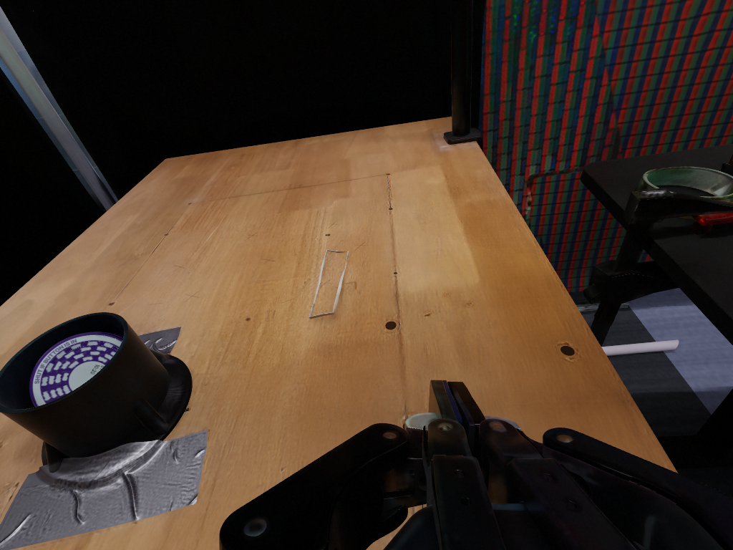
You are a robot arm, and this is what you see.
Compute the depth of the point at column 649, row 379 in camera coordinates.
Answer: ~1.146 metres
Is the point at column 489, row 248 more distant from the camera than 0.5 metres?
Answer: No
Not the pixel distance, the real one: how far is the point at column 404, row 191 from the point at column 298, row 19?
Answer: ~0.448 metres
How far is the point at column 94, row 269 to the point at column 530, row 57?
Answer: ~0.961 metres
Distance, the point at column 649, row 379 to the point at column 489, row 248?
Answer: ~1.133 metres
